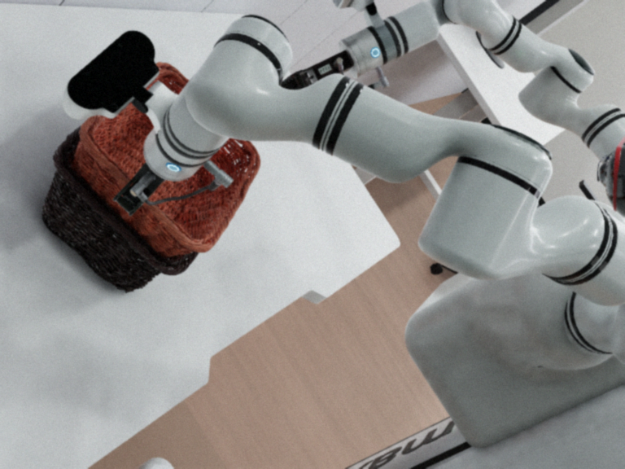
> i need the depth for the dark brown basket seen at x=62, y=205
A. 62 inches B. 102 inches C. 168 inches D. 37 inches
D
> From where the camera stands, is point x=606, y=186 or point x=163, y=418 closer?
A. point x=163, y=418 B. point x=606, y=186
B
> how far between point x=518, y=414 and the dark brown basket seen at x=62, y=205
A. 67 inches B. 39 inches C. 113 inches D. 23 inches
D
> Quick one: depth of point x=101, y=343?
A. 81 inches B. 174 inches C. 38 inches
C
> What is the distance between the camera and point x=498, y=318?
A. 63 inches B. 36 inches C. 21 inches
B
